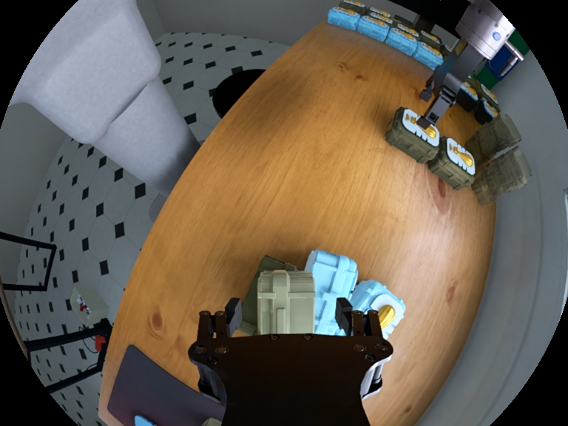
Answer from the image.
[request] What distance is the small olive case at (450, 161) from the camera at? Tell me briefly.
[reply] Roughly 0.266 m.
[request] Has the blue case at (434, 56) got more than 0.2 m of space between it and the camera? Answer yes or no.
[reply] Yes.
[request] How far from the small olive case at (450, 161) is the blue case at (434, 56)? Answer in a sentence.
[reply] It comes to 0.431 m.
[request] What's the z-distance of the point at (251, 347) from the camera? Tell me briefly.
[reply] Looks like 0.076 m.
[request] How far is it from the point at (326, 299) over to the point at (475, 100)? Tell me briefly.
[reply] Just about 0.645 m.
